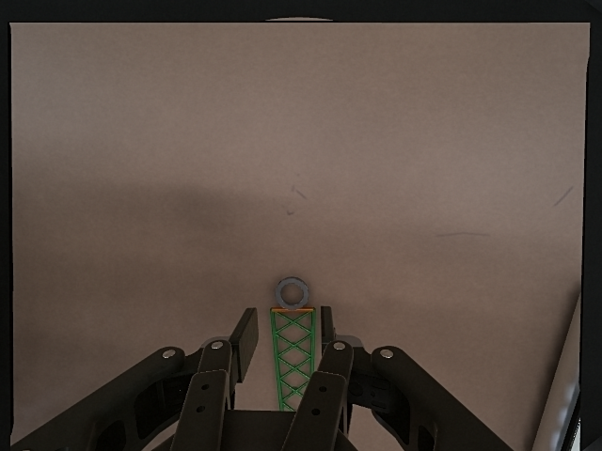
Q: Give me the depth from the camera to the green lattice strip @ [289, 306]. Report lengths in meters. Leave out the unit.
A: 0.220
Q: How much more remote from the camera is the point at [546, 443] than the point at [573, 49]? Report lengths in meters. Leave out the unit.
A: 0.029
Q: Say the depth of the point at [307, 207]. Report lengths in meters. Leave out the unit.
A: 0.213
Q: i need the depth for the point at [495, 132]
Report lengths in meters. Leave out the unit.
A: 0.198
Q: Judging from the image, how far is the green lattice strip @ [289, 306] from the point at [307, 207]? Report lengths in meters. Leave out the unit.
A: 0.081
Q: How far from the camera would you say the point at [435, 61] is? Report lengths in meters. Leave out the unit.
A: 0.193
